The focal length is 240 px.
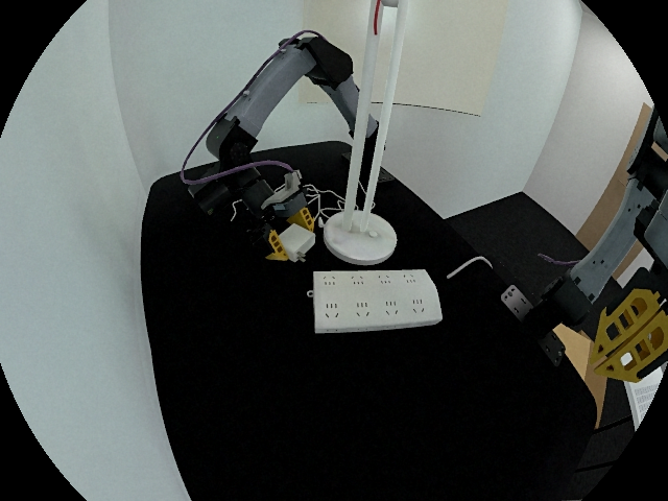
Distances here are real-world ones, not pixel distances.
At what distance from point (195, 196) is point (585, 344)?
58.52 inches

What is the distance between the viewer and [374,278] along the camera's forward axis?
0.391m

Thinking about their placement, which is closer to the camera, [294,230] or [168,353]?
[168,353]

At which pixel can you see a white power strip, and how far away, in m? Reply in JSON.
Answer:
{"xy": [382, 309], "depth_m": 0.350}

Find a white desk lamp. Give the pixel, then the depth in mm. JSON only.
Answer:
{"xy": [367, 244], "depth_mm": 468}

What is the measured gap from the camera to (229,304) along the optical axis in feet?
1.205

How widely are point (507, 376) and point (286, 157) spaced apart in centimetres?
82.2

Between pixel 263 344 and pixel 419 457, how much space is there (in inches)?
10.81

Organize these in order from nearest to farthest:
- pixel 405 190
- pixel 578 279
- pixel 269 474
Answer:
pixel 269 474 < pixel 578 279 < pixel 405 190

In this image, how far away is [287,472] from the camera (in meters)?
0.206

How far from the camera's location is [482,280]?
44.9cm

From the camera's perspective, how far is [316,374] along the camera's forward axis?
1.003 ft

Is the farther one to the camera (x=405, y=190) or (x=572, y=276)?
(x=405, y=190)

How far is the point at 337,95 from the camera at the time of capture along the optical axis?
43.7cm

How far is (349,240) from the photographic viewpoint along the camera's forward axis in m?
0.472

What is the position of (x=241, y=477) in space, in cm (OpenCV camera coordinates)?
(-11.4, 28.1, 19.0)

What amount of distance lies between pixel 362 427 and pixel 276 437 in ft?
0.369

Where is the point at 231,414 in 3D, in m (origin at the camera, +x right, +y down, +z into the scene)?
(-0.136, 0.217, 0.249)

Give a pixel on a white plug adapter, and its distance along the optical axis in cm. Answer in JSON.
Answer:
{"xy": [294, 248], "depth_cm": 42.4}

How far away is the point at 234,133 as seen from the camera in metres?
0.325
